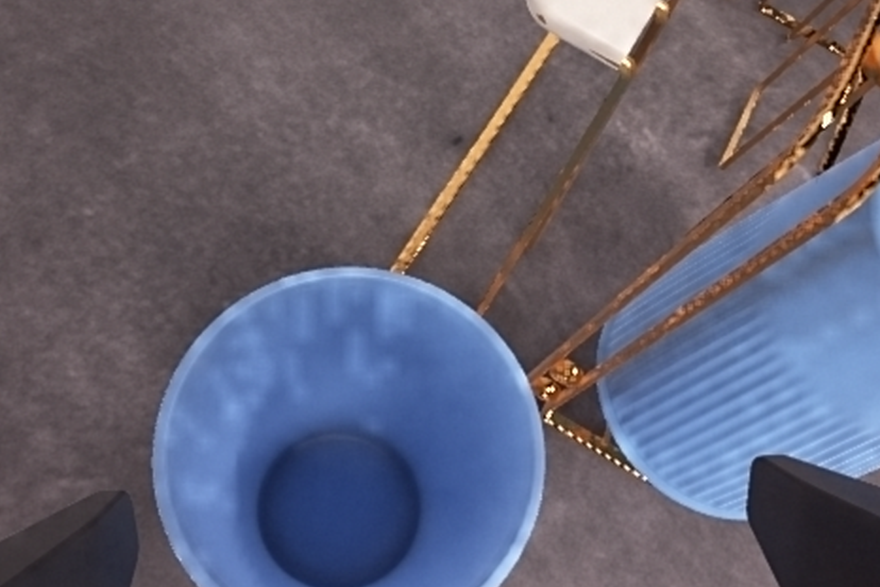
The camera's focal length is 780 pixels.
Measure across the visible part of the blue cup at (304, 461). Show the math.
Physical span ≈ 8.3 cm
Endpoints: (152, 461), (545, 461)
Span in pixels = 545 - 152 = 393 px
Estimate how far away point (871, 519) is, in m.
0.085
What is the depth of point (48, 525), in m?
0.093
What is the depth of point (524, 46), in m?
0.343
